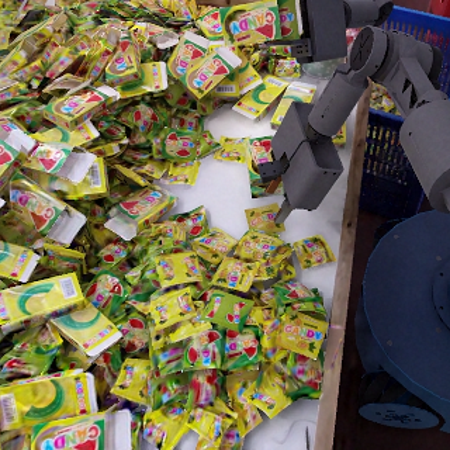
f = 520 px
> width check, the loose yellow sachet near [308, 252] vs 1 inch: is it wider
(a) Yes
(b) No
a
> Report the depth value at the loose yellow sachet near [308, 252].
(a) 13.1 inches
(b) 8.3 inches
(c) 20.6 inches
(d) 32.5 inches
d
